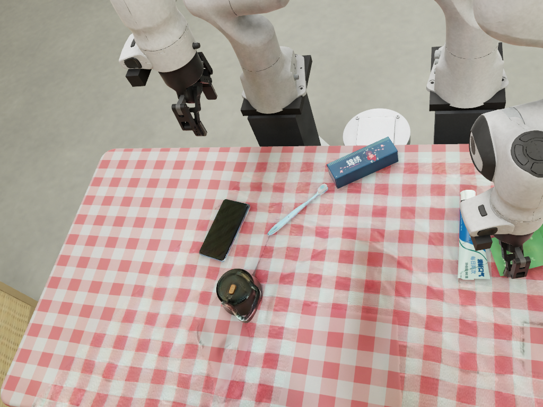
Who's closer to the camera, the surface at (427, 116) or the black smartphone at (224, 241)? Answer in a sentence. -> Between the black smartphone at (224, 241) and the surface at (427, 116), the nearer to the camera turns out to be the black smartphone at (224, 241).
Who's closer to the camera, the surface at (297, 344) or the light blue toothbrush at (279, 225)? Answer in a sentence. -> Between the light blue toothbrush at (279, 225) and the surface at (297, 344), the nearer to the camera turns out to be the surface at (297, 344).
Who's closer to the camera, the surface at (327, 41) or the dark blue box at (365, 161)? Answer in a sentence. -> Between the dark blue box at (365, 161) and the surface at (327, 41), the nearer to the camera turns out to be the dark blue box at (365, 161).
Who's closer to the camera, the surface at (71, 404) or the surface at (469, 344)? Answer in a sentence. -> Between the surface at (469, 344) and the surface at (71, 404), the nearer to the camera turns out to be the surface at (469, 344).
